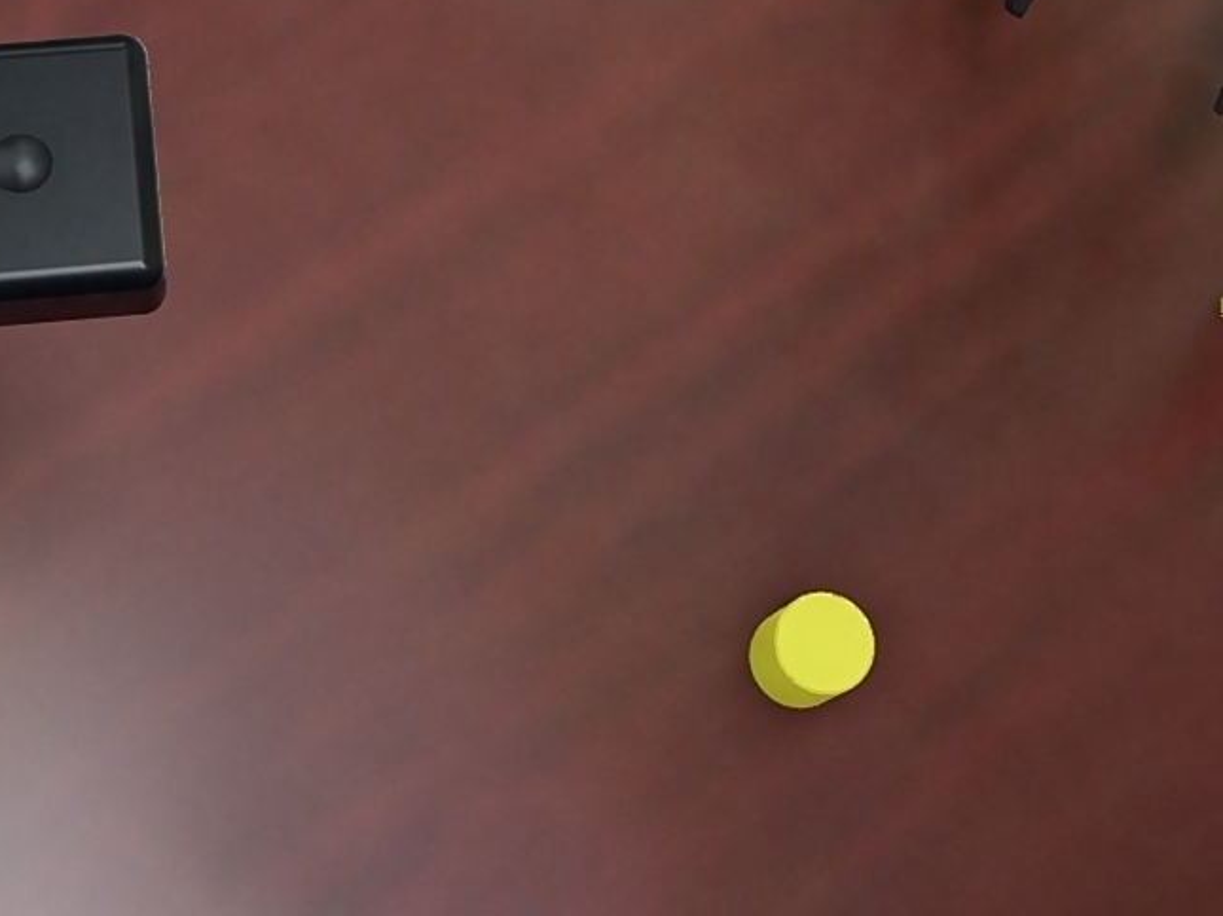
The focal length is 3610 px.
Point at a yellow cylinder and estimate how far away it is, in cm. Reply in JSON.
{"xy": [803, 660], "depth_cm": 88.6}
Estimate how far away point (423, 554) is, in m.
0.905
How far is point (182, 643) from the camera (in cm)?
89.2
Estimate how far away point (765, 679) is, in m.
0.902
